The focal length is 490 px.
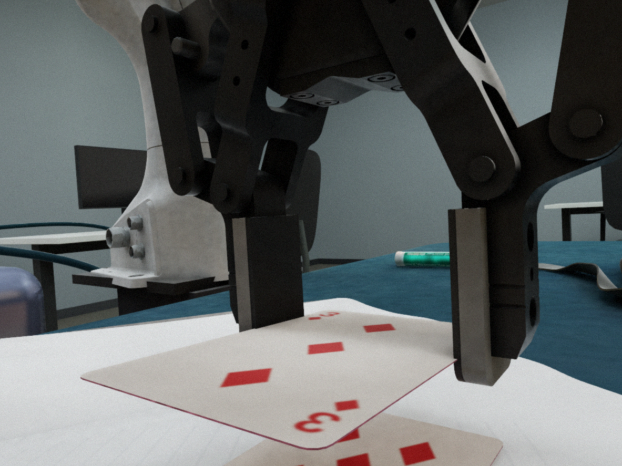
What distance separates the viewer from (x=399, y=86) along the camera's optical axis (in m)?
0.12

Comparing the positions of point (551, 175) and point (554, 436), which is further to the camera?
point (554, 436)

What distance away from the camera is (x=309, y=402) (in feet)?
0.25

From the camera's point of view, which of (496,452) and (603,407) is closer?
(496,452)

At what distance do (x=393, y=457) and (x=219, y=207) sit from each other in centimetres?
8.1

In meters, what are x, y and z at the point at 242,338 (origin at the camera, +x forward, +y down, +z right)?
(0.123, 0.027, -0.017)

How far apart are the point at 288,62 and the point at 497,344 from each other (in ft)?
0.27

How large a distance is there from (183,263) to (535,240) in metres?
0.42

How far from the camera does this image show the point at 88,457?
135 millimetres

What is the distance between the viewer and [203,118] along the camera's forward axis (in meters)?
0.16

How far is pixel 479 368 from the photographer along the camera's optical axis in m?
0.10

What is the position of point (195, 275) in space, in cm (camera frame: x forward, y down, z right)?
(48.1, 4.2, -11.4)

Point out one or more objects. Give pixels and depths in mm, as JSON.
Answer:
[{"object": "playing card", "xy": [286, 393], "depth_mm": 82}]

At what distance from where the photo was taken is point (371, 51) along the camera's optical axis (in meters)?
0.11

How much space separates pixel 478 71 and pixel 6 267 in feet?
1.65

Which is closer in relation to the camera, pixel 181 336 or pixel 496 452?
pixel 496 452

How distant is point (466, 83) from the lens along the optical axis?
94 millimetres

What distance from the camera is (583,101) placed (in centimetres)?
8.3
